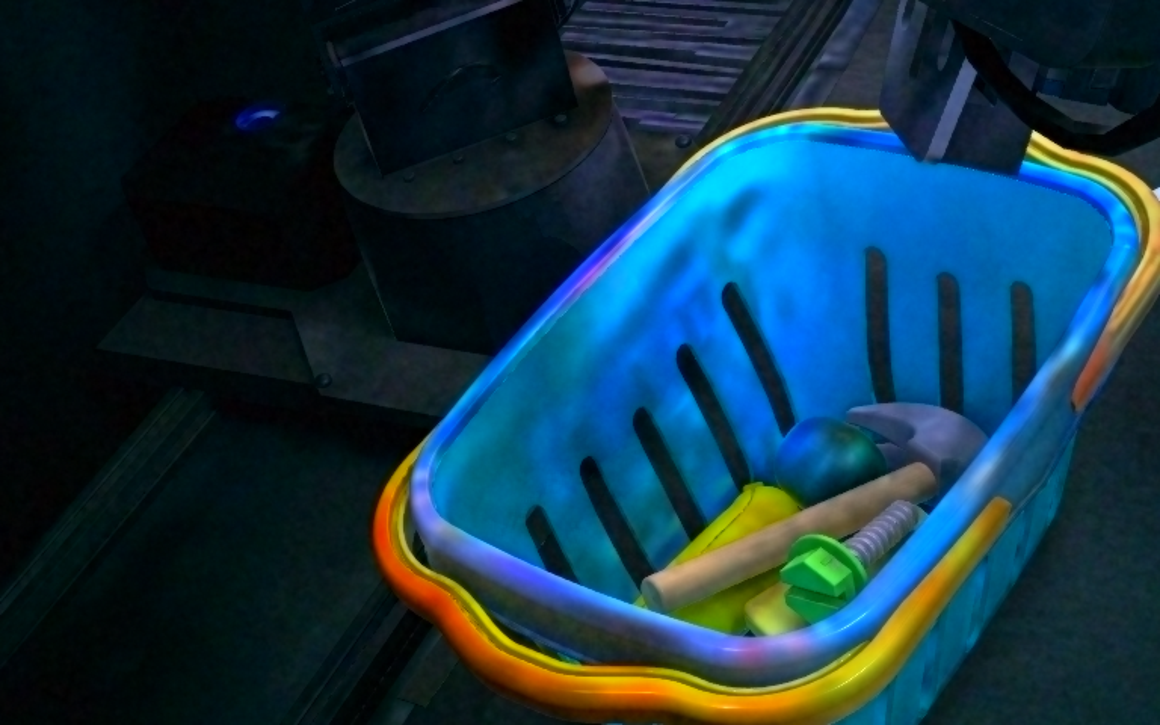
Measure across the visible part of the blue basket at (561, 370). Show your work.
True span: about 19.0 cm
Edges: (574, 273), (1022, 572)
Span in the image = sqrt((1022 - 574)^2 + (572 - 273)^2) = 539 px
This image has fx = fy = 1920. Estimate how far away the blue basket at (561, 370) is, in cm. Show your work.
Depth = focal length * true span / span in the image = 1920 * 19.0 / 539 = 67.7 cm
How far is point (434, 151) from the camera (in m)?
0.804
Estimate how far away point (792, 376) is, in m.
0.771
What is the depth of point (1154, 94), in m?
0.432
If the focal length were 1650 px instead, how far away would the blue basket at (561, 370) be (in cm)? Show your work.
Depth = focal length * true span / span in the image = 1650 * 19.0 / 539 = 58.2 cm
